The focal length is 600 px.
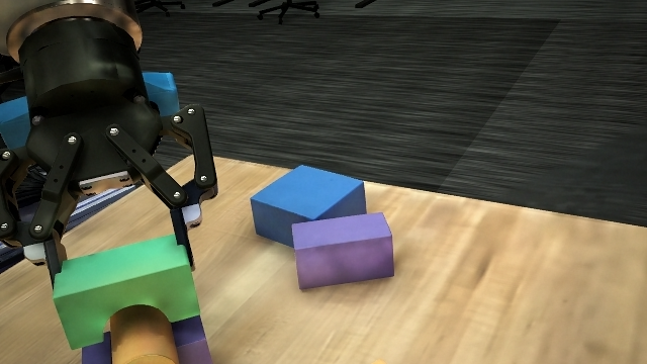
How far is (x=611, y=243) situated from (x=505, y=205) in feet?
0.32

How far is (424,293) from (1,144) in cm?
95.4

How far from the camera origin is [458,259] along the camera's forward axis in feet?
1.60

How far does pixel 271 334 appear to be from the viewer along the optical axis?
0.43 m

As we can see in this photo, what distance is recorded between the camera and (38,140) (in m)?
0.38

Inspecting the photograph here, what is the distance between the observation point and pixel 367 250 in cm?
46.3

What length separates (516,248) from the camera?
495 mm

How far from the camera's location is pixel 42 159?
373 mm

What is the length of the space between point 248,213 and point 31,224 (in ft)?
0.84

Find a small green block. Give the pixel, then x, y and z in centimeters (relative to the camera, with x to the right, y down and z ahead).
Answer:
(88, 307), at (-13.2, 7.1, 33.8)

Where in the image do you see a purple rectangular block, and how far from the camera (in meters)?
[362, 260], 0.466 meters

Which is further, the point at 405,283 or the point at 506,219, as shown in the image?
the point at 506,219

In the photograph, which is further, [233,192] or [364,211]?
[233,192]

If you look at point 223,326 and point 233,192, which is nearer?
point 223,326

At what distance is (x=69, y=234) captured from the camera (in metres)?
0.59

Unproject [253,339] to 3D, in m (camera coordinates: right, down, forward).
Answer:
(-0.050, 0.112, 0.429)

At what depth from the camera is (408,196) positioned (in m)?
0.59

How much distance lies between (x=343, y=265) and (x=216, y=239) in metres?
0.14

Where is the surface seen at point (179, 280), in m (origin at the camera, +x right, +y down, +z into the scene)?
(-0.084, 0.057, 0.350)
